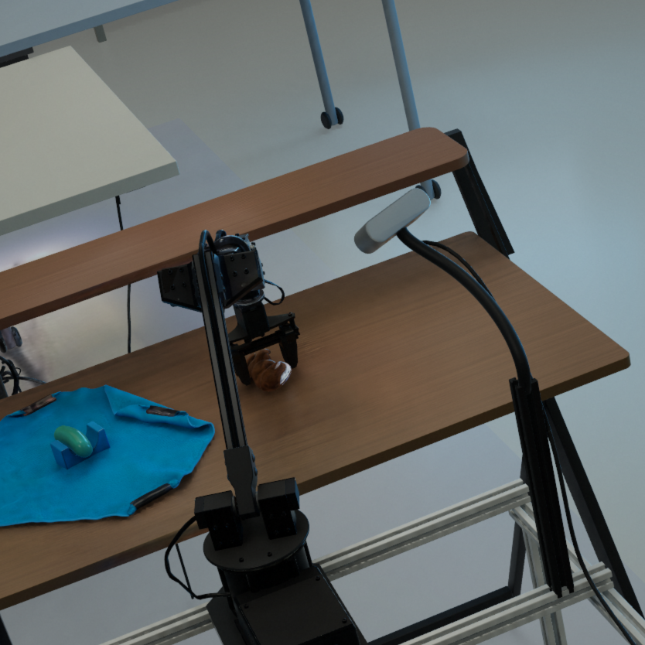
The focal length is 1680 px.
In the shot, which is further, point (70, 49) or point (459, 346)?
point (70, 49)

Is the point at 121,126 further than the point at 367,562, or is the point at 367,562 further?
the point at 121,126

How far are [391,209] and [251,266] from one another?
0.594 ft

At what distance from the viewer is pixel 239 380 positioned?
2083 mm

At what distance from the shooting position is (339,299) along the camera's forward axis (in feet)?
7.284

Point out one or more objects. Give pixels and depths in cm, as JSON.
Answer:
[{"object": "blue block", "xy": [94, 429], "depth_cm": 198.5}, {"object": "blue cloth", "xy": [139, 445], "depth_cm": 198.8}]

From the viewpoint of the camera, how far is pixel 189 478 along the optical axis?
6.244 feet

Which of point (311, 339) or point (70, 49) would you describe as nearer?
point (311, 339)

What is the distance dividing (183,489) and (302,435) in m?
0.154

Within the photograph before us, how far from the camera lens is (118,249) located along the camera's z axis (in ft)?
7.184

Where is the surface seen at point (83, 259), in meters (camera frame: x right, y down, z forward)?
(-0.312, -0.082, 2.186)

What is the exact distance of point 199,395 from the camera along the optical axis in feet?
6.793

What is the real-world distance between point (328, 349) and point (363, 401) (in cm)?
15.0

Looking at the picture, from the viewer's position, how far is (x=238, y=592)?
1.639 metres

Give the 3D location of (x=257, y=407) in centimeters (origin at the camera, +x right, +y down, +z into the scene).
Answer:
(-7.8, 10.2, 201.3)

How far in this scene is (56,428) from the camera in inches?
81.51

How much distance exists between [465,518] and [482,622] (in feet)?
0.640

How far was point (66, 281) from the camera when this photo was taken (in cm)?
213.4
